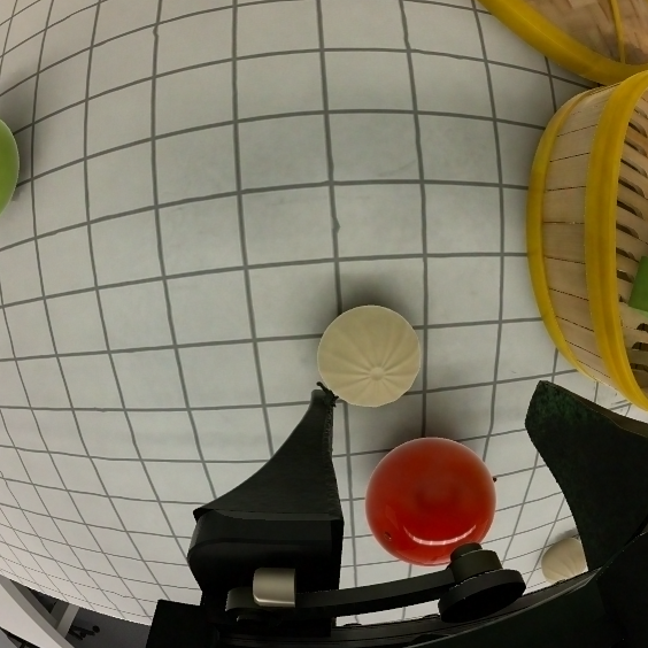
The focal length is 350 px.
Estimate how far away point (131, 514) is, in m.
0.224
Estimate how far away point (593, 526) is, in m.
0.076
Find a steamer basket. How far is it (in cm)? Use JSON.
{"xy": [587, 316], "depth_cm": 14.6}
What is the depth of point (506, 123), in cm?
16.1
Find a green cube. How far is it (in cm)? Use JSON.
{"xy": [646, 290], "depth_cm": 15.2}
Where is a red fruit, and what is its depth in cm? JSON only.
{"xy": [415, 484], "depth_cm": 16.0}
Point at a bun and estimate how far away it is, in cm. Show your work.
Location: (390, 357)
Endpoints: (317, 356), (420, 356)
Span in pixels = 420 - 317 = 103 px
Actual span: about 5.0 cm
Depth = focal length * actual span / span in pixels = 350 * 5.0 / 103 = 17.0 cm
